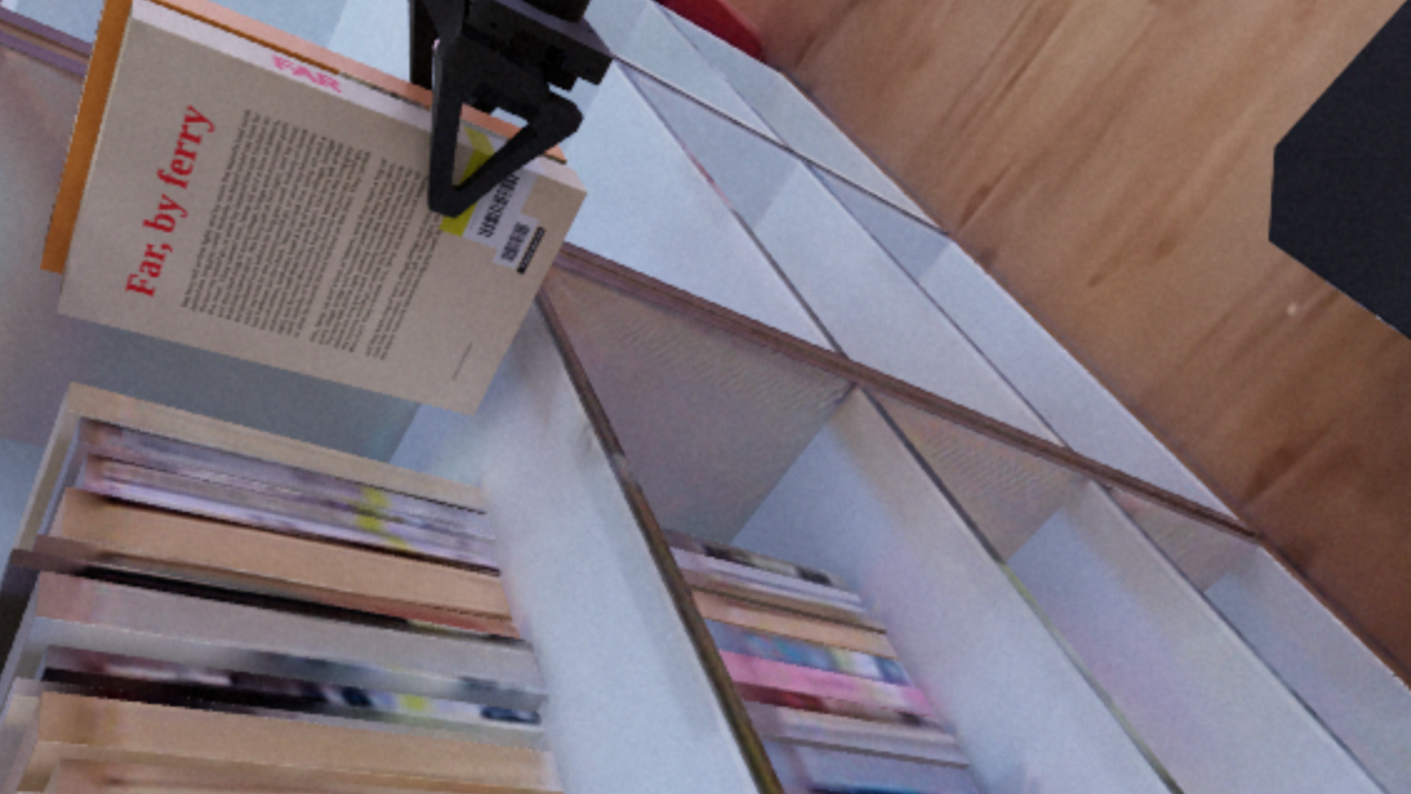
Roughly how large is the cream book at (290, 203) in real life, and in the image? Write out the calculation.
Real size ~ 20.9 cm
Opposite edges: (92, 153), (548, 269)
Apparent size = sqrt((548 - 92)**2 + (269 - 153)**2) = 471 px
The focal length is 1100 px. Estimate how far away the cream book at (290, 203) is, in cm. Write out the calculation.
Depth = focal length * real size / apparent size = 1100 * 20.9 / 471 = 48.8 cm
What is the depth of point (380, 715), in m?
0.457
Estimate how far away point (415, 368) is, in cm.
57.2
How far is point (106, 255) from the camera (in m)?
0.486
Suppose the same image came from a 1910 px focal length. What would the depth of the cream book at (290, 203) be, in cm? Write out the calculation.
Depth = focal length * real size / apparent size = 1910 * 20.9 / 471 = 84.8 cm
